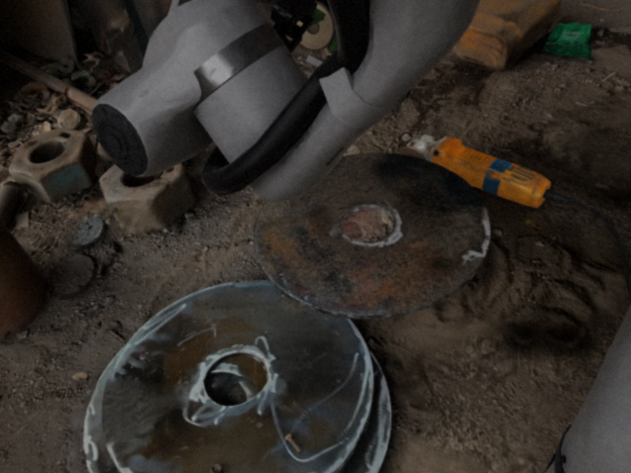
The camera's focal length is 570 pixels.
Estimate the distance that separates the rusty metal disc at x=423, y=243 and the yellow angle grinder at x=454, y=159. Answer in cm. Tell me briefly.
Looks like 27.5 centimetres.
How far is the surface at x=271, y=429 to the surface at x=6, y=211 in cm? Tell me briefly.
Estimated: 74.3 centimetres.
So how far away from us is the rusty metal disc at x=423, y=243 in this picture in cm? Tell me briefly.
87.2 centimetres from the camera.
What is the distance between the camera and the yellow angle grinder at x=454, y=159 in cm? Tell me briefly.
Approximately 107.9 centimetres.
